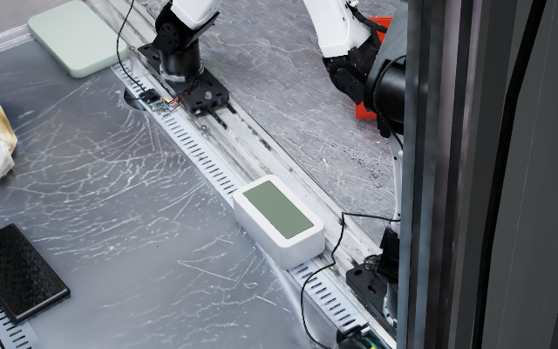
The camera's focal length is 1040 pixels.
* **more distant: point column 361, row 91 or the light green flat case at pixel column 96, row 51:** the light green flat case at pixel column 96, row 51
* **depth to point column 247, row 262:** 1.41 m
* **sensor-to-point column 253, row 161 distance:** 1.57 m
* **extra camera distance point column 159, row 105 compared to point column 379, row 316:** 0.34 m
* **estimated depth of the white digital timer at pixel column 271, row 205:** 1.42 m
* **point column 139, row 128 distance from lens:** 1.63 m
